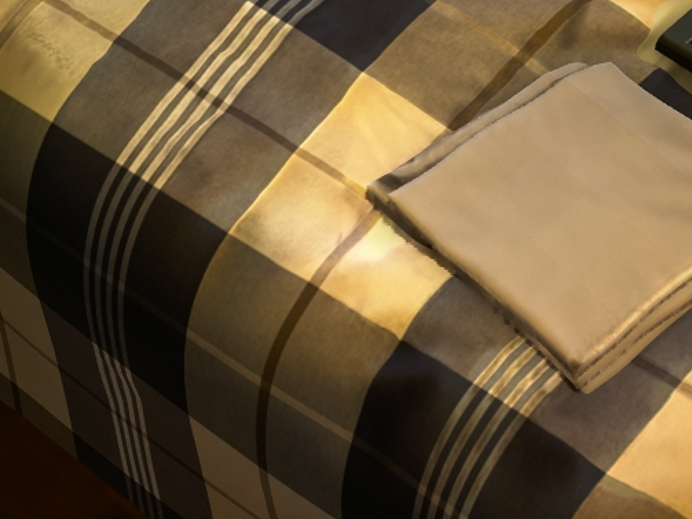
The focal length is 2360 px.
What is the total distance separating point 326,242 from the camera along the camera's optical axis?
1535 mm

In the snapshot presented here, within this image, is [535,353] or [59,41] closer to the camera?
[535,353]

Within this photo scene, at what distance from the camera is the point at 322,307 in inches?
59.70

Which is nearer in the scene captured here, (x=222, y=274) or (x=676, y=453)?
(x=676, y=453)

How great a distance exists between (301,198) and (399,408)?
165 mm

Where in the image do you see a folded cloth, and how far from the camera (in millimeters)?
[522,214], 1508 millimeters

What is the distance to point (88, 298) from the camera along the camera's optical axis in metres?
1.636

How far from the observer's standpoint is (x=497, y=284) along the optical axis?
148.1 cm

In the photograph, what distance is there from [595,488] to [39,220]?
17.98 inches

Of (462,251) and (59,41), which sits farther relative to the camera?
(59,41)

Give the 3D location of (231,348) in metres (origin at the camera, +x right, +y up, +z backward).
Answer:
(-0.075, -0.059, -1.547)

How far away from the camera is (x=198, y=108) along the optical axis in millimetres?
1597

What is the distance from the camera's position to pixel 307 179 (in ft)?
5.114

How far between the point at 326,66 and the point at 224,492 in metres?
0.308

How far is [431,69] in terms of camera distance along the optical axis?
5.212 ft

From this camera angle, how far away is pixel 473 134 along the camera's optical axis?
1558 millimetres

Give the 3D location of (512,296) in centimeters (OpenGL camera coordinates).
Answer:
(10.4, -2.3, -147.4)

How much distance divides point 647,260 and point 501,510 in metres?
0.183
